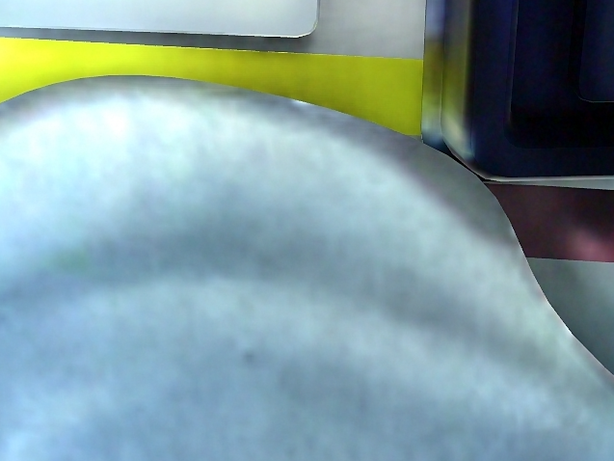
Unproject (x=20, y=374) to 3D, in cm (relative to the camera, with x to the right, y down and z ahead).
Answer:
(-4.1, 2.0, 16.4)

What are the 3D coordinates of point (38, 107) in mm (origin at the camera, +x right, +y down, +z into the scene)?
(-39, -18, 167)

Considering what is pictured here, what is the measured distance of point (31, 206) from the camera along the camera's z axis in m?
0.166

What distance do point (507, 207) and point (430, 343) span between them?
4.7 cm

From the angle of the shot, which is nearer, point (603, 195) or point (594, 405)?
point (594, 405)

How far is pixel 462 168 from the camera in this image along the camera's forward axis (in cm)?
16.6

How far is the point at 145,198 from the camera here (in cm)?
16.2

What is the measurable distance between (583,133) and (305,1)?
50 millimetres

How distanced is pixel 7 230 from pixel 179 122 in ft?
0.097

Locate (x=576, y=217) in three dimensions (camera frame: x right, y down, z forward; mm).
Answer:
(46, -2, 200)

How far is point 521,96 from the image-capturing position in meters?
0.184

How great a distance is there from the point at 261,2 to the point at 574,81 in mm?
51

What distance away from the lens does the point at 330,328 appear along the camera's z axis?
157 mm

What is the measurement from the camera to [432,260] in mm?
162

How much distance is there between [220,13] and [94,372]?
0.052 meters

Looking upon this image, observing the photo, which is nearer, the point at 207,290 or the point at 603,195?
the point at 207,290

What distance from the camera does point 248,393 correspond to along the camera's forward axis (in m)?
0.154

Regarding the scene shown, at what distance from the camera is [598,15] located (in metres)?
0.174

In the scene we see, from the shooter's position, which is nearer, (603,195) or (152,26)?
(152,26)

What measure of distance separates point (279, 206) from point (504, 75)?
0.040m

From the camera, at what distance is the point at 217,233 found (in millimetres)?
161
